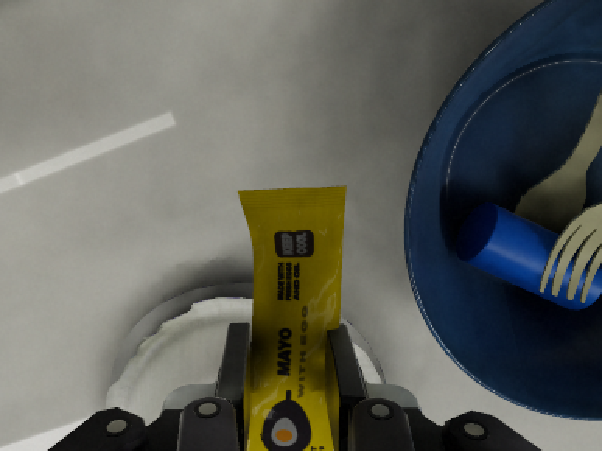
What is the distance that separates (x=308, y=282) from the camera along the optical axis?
14.6 centimetres

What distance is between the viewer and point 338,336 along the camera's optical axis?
0.486 feet

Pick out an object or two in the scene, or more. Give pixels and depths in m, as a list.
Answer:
- plastic utensil (549, 207): 0.256 m
- blue cylinder (500, 244): 0.231 m

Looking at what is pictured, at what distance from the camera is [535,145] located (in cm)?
24.8

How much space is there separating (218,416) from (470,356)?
137mm

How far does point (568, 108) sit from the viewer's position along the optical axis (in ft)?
0.796

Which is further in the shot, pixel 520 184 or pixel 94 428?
pixel 520 184

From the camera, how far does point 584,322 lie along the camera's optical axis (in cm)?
25.4

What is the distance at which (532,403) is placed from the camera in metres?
0.218

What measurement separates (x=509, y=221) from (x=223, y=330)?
14.0 cm

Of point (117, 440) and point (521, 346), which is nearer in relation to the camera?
point (117, 440)

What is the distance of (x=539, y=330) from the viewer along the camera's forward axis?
0.819 feet

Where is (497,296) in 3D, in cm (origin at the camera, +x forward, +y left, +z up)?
(25.7, -9.5, -3.4)

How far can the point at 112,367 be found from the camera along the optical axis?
0.906 feet

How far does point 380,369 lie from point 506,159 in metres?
0.126

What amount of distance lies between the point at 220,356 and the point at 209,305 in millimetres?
26

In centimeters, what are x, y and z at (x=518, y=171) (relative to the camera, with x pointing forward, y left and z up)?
(25.1, -10.3, 2.6)

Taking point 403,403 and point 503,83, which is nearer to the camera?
point 403,403
